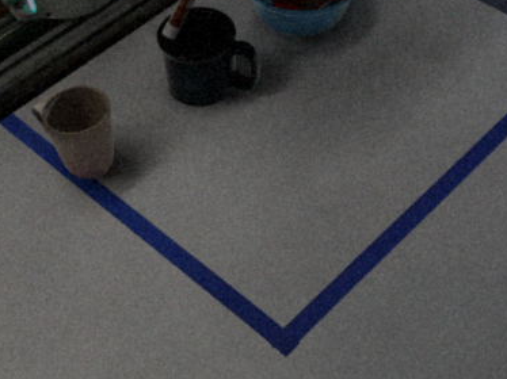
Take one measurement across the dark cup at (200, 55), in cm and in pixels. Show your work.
True size ≈ 11.4 cm
Edges: (164, 68), (245, 41)
Size in pixels = √((245 − 164)² + (68 − 41)²) = 85 px
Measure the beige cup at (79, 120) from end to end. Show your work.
True size ≈ 11.3 cm
Edges: (61, 90), (108, 167)
Size in pixels = √((108 − 61)² + (167 − 90)²) = 90 px
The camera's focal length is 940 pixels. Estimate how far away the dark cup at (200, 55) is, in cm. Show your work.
Depth = focal length × true size / size in pixels = 940 × 11.4 / 85 = 126.1 cm
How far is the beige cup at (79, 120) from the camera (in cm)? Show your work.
Depth = focal length × true size / size in pixels = 940 × 11.3 / 90 = 118.0 cm
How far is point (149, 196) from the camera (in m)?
1.172
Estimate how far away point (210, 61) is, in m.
1.211
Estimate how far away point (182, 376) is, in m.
1.007
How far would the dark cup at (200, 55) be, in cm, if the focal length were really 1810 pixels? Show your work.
Depth = focal length × true size / size in pixels = 1810 × 11.4 / 85 = 242.8 cm
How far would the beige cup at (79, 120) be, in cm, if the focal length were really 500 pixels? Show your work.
Depth = focal length × true size / size in pixels = 500 × 11.3 / 90 = 62.8 cm
